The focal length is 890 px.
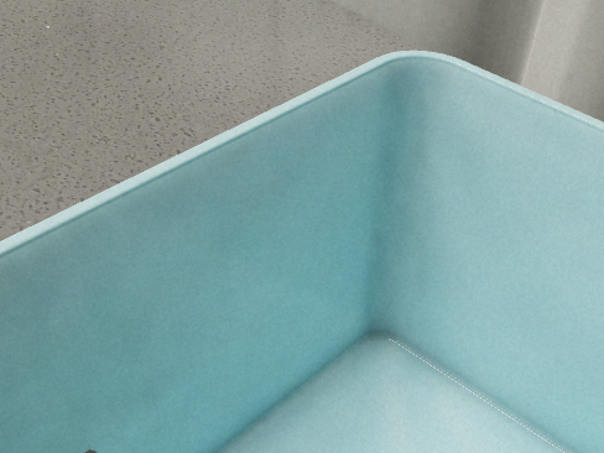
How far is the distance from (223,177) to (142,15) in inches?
11.83

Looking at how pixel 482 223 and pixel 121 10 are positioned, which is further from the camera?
pixel 121 10

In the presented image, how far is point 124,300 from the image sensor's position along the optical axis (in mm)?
194

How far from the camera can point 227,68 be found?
43.8 centimetres

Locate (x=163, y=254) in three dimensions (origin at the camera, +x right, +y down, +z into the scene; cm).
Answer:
(-3.1, 0.6, 19.8)

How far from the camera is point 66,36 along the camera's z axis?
45.2cm

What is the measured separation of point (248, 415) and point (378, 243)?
6.4 centimetres

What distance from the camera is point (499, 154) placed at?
238 mm

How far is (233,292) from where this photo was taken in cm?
22.4

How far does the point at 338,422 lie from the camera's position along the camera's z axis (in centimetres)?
26.1

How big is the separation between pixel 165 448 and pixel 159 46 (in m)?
0.27

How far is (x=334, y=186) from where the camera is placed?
0.24 metres

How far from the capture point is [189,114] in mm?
401

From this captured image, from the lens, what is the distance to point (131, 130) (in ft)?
1.27

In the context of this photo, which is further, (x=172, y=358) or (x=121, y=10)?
(x=121, y=10)

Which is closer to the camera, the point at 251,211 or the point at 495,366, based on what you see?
the point at 251,211

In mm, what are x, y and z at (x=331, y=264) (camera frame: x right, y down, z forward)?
(8, 11, 254)

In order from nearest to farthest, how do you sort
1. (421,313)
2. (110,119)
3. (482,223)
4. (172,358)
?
1. (172,358)
2. (482,223)
3. (421,313)
4. (110,119)

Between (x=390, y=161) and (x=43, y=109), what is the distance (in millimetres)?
201

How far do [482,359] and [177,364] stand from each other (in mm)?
99

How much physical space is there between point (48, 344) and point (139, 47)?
0.957ft

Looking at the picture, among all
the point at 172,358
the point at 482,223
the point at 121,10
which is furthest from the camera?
the point at 121,10

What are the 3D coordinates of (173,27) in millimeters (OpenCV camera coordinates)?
(-68, -105, 469)
